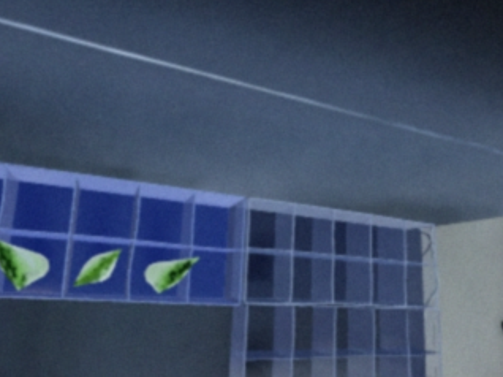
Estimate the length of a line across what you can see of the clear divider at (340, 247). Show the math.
Real size ≈ 14.2 cm
Opposite edges: (339, 304), (341, 210)
Apparent size = √((341 − 339)² + (304 − 210)²) = 94 px
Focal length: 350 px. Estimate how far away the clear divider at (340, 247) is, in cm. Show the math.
Depth = focal length × real size / apparent size = 350 × 14.2 / 94 = 52.9 cm
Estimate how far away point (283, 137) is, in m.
0.253
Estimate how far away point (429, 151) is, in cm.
26.8
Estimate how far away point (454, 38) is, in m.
0.146
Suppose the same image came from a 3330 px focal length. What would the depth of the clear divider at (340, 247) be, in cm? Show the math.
Depth = focal length × real size / apparent size = 3330 × 14.2 / 94 = 503.0 cm
